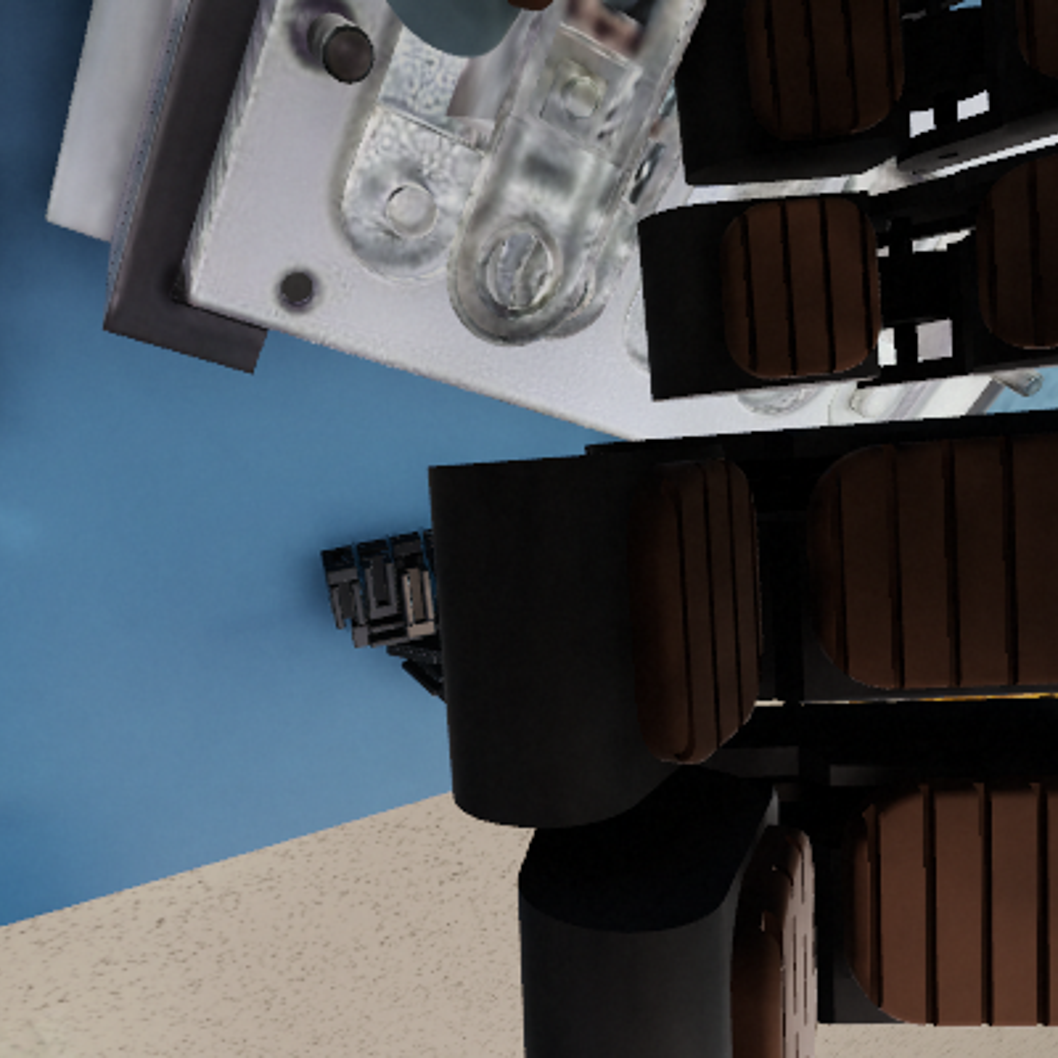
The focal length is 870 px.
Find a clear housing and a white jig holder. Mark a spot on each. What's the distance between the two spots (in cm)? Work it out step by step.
Clear housing: pixel (583, 78), depth ≈ 9.1 cm
White jig holder: pixel (160, 181), depth ≈ 11.2 cm
Gap in the image plane ≈ 5.2 cm
Depth gap = 11.2 - 9.1 = 2.1 cm
Distance = √(gap in the image plane² + depth gap²) = √(5.2² + 2.1²) = 5.6 cm
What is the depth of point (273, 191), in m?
0.12
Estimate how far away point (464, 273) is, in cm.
9.4
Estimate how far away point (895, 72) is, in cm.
9.0
